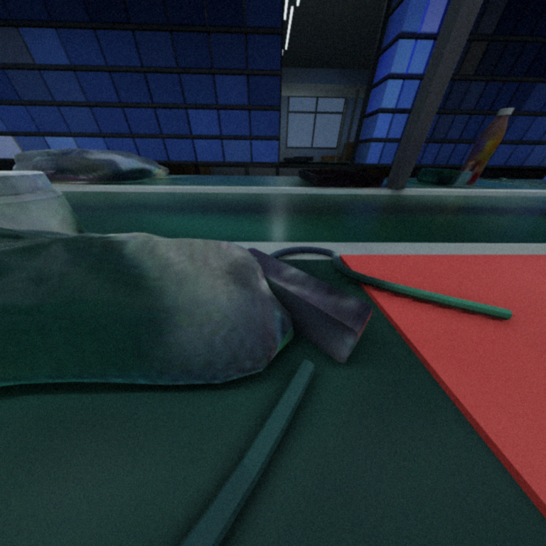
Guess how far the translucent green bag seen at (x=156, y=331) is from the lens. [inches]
2.1

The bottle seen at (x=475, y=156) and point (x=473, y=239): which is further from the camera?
bottle seen at (x=475, y=156)

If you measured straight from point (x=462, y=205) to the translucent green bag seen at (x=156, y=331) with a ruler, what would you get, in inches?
23.8

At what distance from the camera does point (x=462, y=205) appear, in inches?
15.3

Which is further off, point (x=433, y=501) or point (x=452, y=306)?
point (x=452, y=306)

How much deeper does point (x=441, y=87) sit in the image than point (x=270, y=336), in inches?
11.7

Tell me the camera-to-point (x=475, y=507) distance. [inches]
1.7

